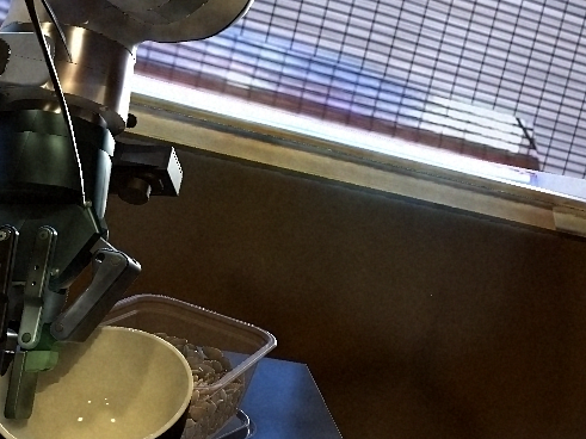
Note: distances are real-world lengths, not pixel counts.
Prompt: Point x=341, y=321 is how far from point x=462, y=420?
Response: 0.37 meters

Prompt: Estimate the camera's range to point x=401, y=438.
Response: 1.55 meters

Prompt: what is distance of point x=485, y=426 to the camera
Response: 1.59 meters

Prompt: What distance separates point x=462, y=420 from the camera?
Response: 1.57 meters

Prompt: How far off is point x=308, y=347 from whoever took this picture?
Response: 1.47 meters

